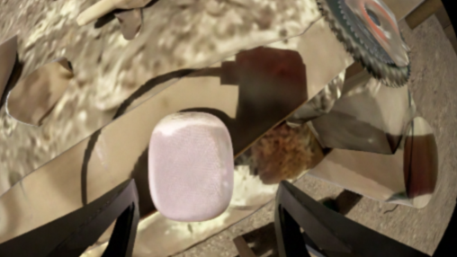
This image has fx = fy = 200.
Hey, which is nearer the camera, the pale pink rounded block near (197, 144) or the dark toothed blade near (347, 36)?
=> the pale pink rounded block
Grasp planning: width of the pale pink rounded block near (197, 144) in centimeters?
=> 4.7 cm
